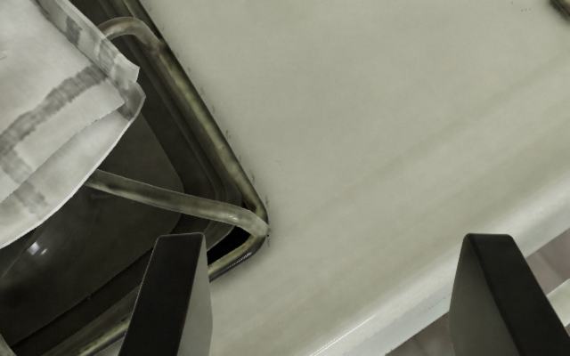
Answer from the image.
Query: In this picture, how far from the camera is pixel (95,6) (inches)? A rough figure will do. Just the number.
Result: 12
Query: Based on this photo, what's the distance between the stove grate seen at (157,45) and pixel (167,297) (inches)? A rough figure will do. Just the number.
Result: 8
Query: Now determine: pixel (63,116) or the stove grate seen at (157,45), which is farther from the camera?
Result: stove grate seen at (157,45)
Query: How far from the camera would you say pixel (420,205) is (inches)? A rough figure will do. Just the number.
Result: 10
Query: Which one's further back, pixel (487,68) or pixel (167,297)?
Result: pixel (487,68)
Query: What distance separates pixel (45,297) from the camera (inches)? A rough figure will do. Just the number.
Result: 10
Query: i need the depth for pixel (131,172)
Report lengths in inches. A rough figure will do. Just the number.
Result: 11
